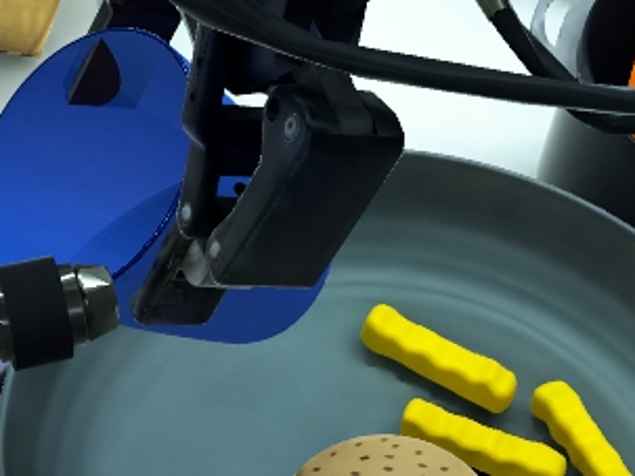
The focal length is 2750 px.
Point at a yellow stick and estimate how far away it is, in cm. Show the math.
Pixel: (432, 363)
Edge pixels: (364, 320), (513, 396)
Size in the image = √((513 - 364)² + (396 - 320)²) = 167 px
Physical size ≈ 5.3 cm
Depth = focal length · physical size / size in the image = 2750 · 5.3 / 167 = 87.3 cm
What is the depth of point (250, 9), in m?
0.541
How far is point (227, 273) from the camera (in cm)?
66.5
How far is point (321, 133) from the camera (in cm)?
63.5
